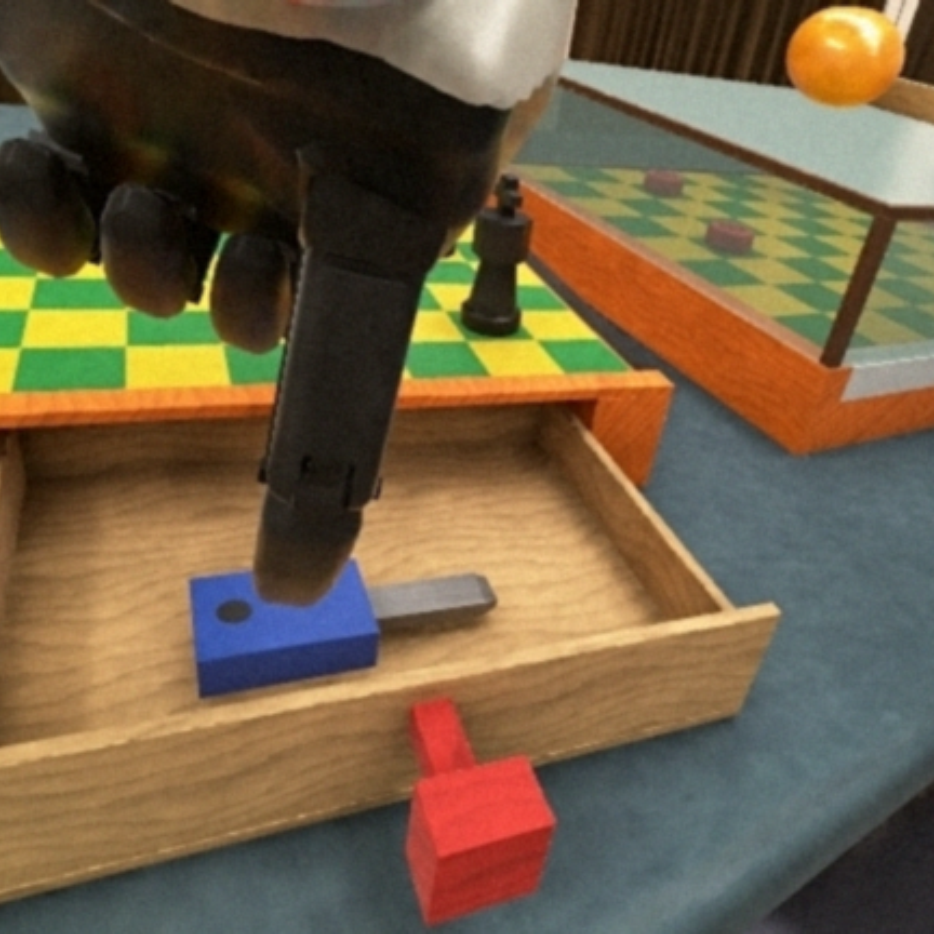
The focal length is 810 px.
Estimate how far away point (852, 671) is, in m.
0.234
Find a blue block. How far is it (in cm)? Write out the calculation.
Position in the image: (223, 649)
Opposite edges: (195, 638), (497, 600)
Size in the image = √((497 − 195)² + (638 − 600)²) = 304 px
Physical size ≈ 7.3 cm
Depth = focal length × physical size / size in the image = 810 × 7.3 / 304 = 19.5 cm
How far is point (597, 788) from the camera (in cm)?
18.6
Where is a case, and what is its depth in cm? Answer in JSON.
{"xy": [898, 221], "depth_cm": 29.0}
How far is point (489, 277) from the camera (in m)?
0.277
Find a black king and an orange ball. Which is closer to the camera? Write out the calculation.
Black king: pixel (498, 286), depth ≈ 27.8 cm
Orange ball: pixel (842, 55), depth ≈ 52.0 cm
Depths: 27.8 < 52.0
Closer to the camera: black king
